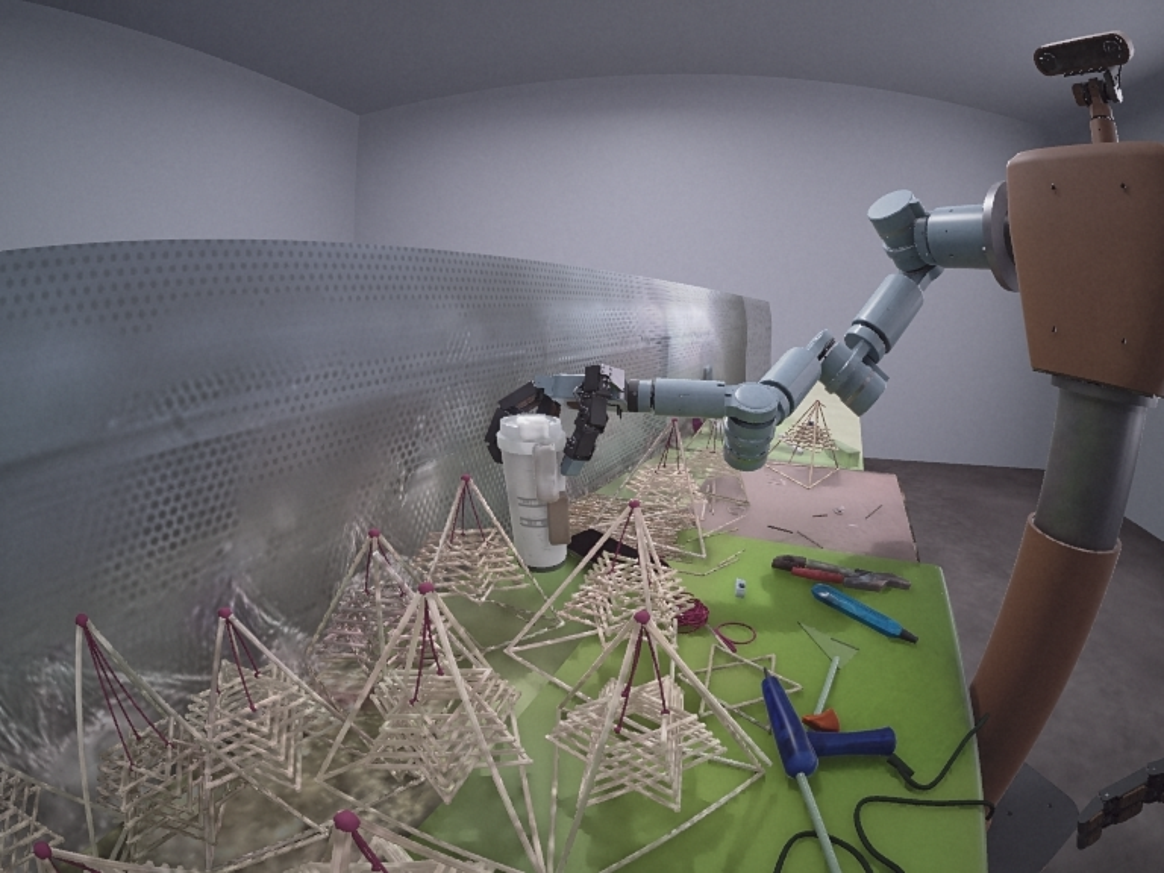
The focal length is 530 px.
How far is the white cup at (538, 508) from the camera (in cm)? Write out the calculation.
True size ≈ 7.3 cm
Endpoints: (510, 512), (568, 504)
Size in the image = √((568 - 510)² + (512 - 504)²) = 59 px
Distance from the camera = focal length · true size / size in the image = 530 · 7.3 / 59 = 65.6 cm
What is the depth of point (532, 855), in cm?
26.4
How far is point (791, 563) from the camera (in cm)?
67.9
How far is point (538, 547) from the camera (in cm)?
64.0
